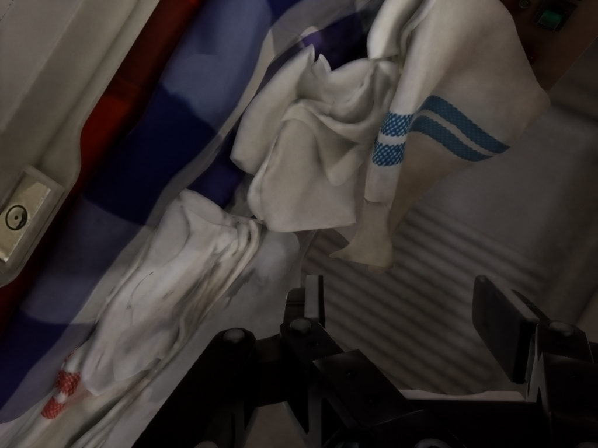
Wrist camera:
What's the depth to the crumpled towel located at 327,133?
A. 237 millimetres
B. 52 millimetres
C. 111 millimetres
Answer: A
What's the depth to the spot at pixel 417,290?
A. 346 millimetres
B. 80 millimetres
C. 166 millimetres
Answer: A
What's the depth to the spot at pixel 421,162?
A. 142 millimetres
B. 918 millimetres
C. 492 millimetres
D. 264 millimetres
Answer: D
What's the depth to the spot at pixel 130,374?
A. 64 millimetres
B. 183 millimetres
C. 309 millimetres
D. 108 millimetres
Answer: B
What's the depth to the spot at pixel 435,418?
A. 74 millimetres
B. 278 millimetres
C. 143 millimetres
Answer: A
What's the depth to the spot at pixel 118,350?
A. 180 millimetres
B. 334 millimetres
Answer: A
